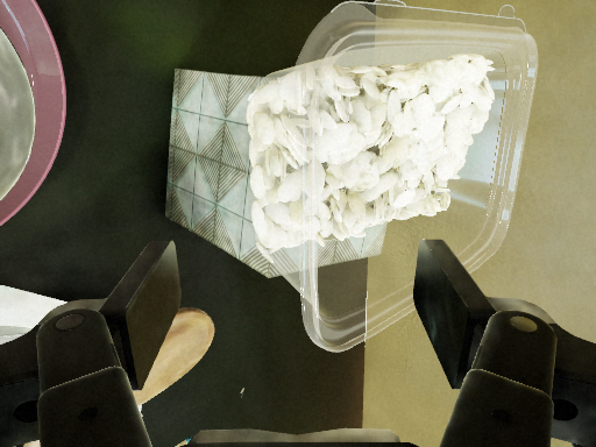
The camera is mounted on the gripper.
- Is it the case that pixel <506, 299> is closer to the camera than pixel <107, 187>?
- yep
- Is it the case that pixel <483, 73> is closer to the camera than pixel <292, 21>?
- yep
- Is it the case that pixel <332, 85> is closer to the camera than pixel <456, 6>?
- yep
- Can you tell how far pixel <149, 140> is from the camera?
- Roughly 306mm.
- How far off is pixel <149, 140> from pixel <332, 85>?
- Roughly 173mm.
